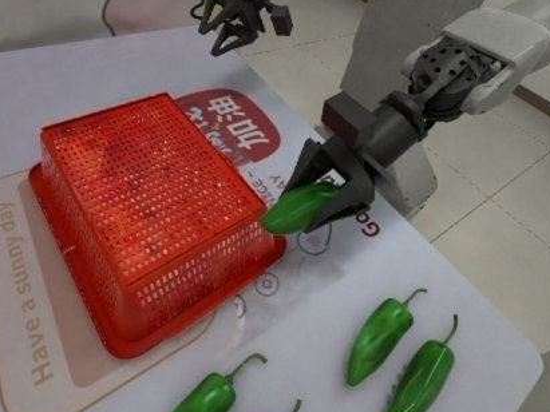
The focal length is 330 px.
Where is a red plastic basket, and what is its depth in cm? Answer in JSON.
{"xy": [134, 325], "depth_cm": 36.7}
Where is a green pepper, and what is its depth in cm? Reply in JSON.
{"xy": [420, 371], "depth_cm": 38.2}
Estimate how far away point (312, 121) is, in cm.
190.9
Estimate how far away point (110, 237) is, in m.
0.365
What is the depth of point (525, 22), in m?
0.392
